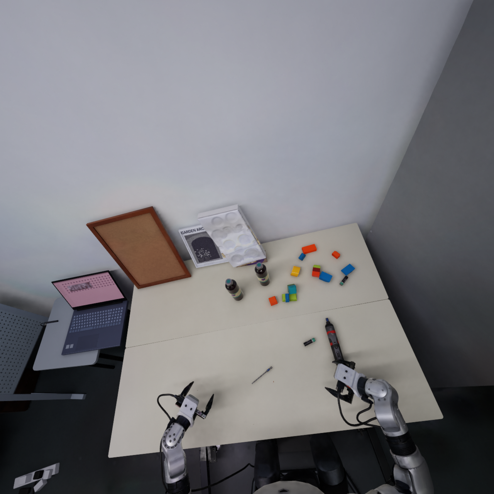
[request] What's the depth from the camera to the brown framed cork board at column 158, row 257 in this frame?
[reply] The depth is 1148 mm.
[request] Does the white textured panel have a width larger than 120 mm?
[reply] yes
